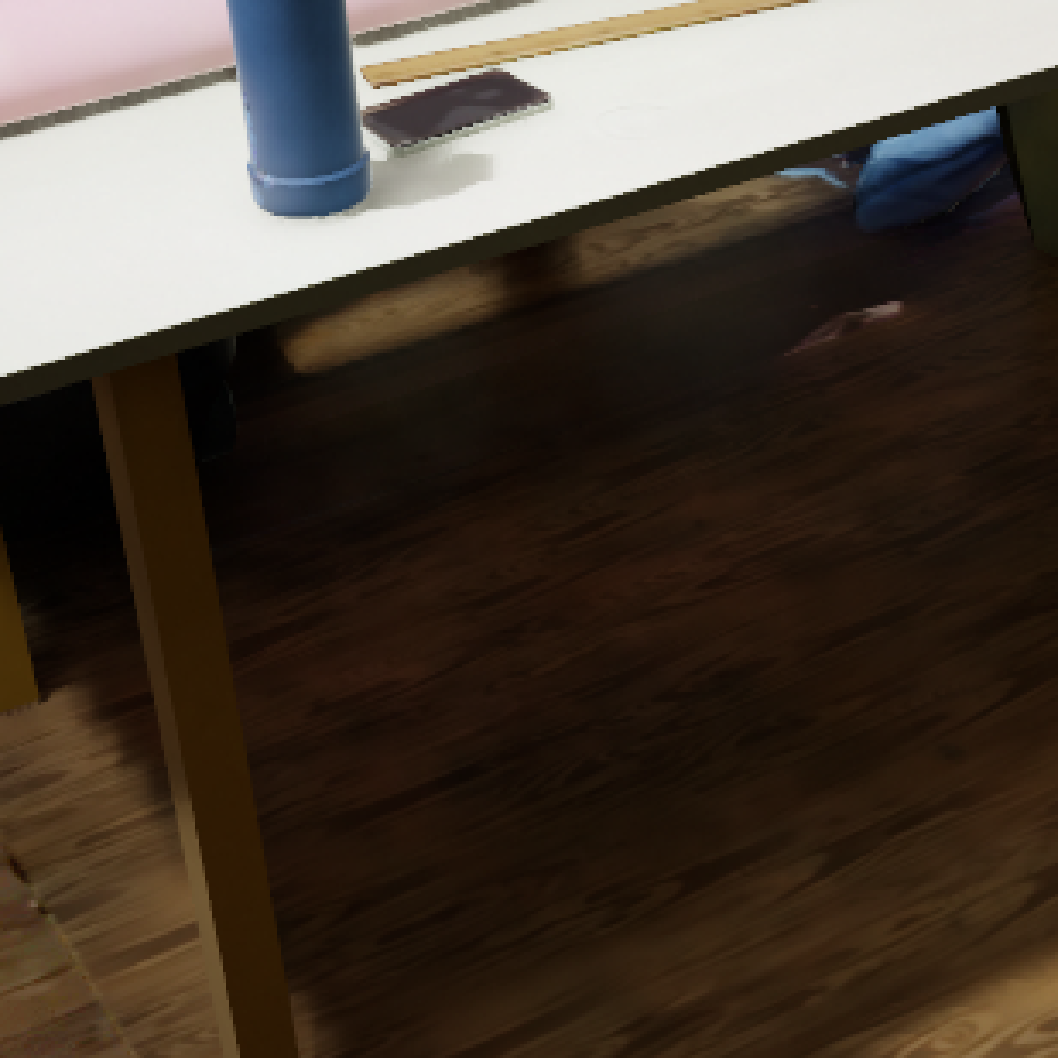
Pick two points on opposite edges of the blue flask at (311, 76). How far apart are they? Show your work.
Real span ≈ 8.7 cm
Edges: (240, 86), (355, 71)
Span in the image = √((355 − 240)² + (86 − 71)²) = 116 px
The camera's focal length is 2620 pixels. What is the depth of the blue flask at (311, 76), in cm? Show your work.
Depth = focal length × real span / span in the image = 2620 × 8.7 / 116 = 196.5 cm
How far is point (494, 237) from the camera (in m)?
2.015
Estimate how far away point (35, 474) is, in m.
3.169
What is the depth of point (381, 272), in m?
1.971
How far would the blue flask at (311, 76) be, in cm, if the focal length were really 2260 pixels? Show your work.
Depth = focal length × real span / span in the image = 2260 × 8.7 / 116 = 169.5 cm
